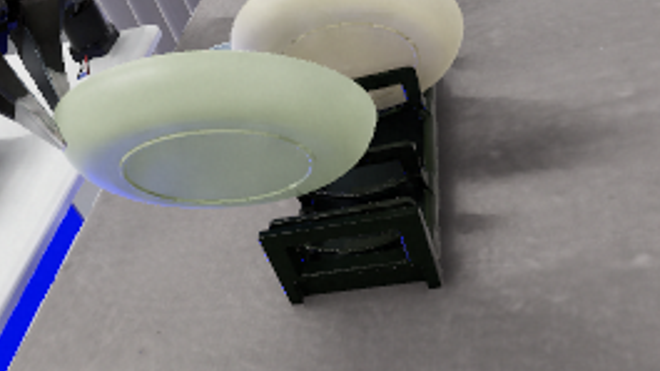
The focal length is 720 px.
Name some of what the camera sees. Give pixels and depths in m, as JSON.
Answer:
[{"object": "green plate", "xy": [163, 105], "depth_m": 0.350}]

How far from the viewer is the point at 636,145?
561 millimetres

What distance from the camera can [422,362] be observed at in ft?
1.575

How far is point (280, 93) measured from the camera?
35.7 cm

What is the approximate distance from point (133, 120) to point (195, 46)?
0.592 metres

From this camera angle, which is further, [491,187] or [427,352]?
[491,187]

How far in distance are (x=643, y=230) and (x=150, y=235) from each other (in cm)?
41.3

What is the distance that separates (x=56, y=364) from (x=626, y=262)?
1.437 ft

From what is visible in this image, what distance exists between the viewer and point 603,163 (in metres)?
0.558

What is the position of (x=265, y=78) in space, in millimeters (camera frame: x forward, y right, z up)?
(352, -32, 53)

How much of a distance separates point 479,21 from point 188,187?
43.0 cm

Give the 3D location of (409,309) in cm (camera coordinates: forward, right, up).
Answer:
(51.3, 5.5, -8.7)

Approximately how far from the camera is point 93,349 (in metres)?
0.579

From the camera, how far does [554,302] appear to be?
0.483 meters

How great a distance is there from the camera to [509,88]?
65.9 centimetres

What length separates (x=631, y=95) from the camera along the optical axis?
603 millimetres

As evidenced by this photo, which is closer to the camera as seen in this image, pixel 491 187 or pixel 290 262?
pixel 290 262
